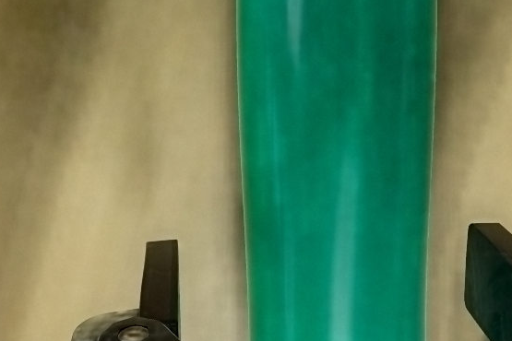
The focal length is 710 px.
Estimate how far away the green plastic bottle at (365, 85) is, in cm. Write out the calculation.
True size ≈ 4.5 cm
Endpoints: (238, 85), (435, 85)
Size in pixels = 435 - 238 = 197 px
Distance from the camera = focal length * true size / size in pixels = 710 * 4.5 / 197 = 16.2 cm
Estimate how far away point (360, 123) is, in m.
0.156
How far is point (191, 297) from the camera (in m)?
0.196
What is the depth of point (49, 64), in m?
0.181
